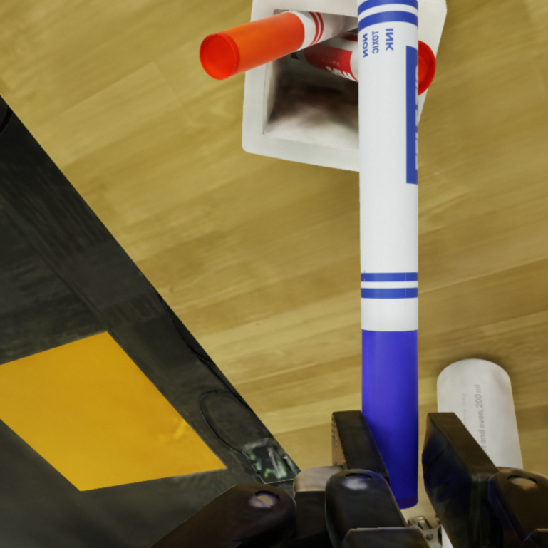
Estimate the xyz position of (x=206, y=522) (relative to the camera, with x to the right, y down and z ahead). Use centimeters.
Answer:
(-1.1, 4.2, 10.5)

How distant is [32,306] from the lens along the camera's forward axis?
1622 millimetres

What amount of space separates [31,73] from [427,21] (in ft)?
0.79

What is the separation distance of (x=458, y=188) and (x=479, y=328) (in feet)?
0.36

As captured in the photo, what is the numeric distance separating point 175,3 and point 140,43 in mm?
30

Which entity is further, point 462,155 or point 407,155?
point 462,155

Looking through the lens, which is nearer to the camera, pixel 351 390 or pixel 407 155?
pixel 407 155

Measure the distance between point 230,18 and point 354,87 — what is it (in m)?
0.08

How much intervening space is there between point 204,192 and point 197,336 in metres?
0.13

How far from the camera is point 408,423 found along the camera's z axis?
0.15m

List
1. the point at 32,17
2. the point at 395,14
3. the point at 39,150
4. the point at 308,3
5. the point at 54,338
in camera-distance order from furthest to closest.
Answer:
the point at 54,338, the point at 39,150, the point at 32,17, the point at 308,3, the point at 395,14

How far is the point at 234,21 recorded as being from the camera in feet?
1.08

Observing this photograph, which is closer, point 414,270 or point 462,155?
point 414,270

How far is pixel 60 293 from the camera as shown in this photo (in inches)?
61.92

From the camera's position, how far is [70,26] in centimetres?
34.5

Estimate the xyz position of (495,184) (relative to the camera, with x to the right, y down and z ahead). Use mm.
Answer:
(123, -50, 364)

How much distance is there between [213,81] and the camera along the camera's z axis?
0.35m

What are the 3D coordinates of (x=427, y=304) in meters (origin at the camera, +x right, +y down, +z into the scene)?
(0.102, 0.020, 0.426)

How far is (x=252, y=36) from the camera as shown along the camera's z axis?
7.99 inches

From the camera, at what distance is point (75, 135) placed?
1.272 ft

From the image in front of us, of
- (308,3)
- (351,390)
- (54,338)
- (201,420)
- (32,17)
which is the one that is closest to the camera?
(308,3)

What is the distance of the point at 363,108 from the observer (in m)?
0.16

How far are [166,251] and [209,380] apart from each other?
1296mm
